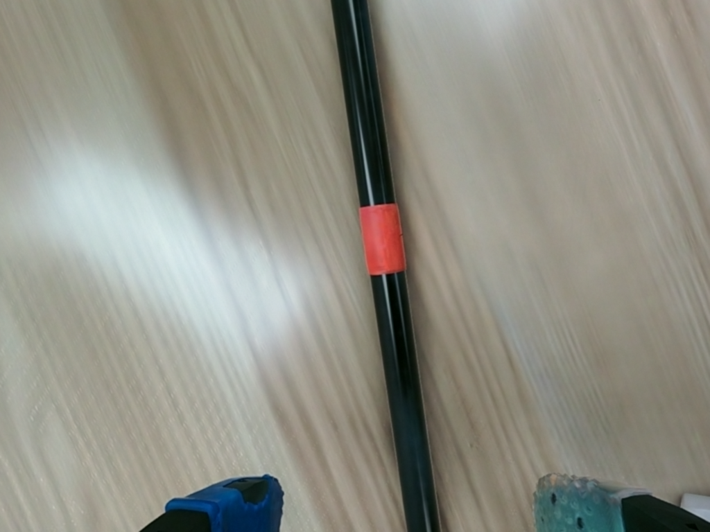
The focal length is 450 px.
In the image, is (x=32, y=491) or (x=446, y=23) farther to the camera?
(x=32, y=491)

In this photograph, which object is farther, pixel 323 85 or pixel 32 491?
pixel 32 491

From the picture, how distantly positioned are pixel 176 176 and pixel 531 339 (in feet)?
0.427

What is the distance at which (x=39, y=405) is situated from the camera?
164 millimetres

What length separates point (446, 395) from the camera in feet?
0.488

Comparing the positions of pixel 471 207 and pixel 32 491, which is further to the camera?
pixel 32 491

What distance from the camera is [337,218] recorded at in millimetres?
148

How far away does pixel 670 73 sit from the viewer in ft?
0.443

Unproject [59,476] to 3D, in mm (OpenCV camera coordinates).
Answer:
(-109, 78, 165)

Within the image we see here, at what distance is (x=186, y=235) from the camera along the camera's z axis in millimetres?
154

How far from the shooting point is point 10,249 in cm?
16.1

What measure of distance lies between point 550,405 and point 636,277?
4.9 centimetres

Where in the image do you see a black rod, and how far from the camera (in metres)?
(394, 296), 0.136 metres

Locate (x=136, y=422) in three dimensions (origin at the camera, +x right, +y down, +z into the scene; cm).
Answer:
(-7.8, 5.6, 16.1)

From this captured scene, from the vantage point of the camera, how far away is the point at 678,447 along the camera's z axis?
0.142 meters

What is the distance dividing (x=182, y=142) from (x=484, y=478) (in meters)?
0.152

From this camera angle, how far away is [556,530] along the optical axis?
0.323 ft
